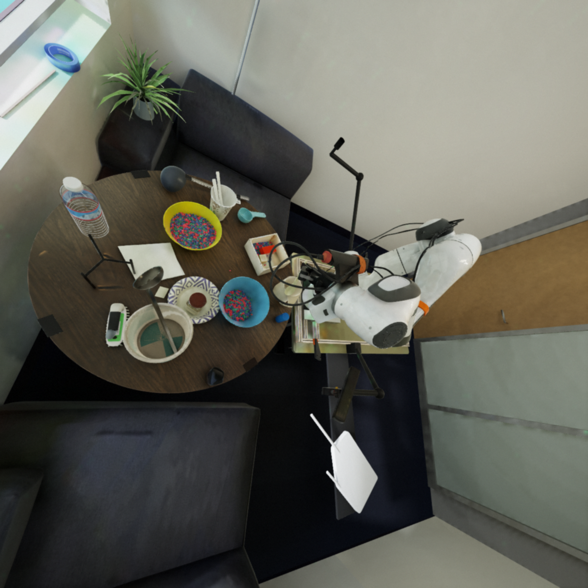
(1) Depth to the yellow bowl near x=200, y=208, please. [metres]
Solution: 0.739
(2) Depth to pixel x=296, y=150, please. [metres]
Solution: 1.610
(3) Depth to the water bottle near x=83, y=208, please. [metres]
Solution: 0.494
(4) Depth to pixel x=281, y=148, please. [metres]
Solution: 1.547
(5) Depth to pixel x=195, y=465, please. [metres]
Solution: 1.106
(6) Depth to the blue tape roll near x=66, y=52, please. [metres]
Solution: 0.861
